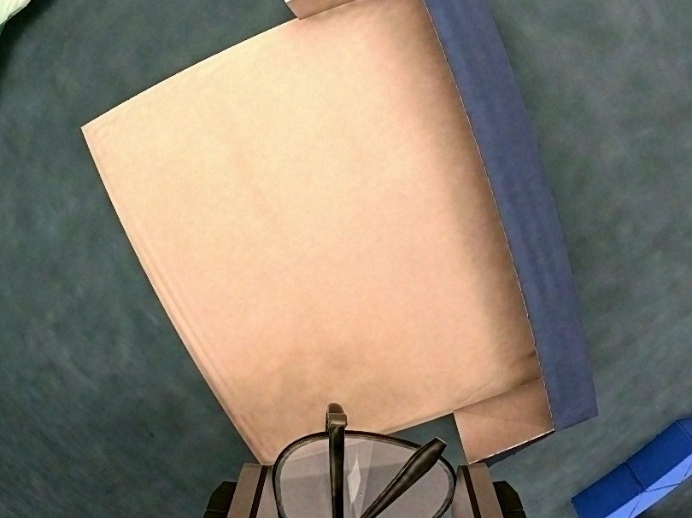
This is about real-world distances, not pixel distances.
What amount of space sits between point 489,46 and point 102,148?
0.429 feet

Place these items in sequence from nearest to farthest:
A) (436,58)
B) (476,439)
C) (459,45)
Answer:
(459,45), (436,58), (476,439)

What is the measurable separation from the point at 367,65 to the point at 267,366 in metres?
0.114

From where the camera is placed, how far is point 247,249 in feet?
0.523

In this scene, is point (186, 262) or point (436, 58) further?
point (186, 262)

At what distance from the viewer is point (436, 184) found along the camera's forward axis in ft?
0.492

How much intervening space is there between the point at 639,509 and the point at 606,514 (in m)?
0.018

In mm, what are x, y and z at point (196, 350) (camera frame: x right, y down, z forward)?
(-58, 36, 174)

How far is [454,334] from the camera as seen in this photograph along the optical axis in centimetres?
16.8

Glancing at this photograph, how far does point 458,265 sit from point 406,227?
2.3cm

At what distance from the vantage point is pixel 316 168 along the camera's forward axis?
149 millimetres

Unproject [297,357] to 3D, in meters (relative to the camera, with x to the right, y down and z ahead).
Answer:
(-0.018, 0.037, 0.173)

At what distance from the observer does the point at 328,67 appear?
0.138m

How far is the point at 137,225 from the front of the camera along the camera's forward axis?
6.21 inches

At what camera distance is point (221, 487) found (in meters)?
0.108

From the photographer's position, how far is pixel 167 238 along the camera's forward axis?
159mm

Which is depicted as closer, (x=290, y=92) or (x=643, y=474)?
(x=290, y=92)
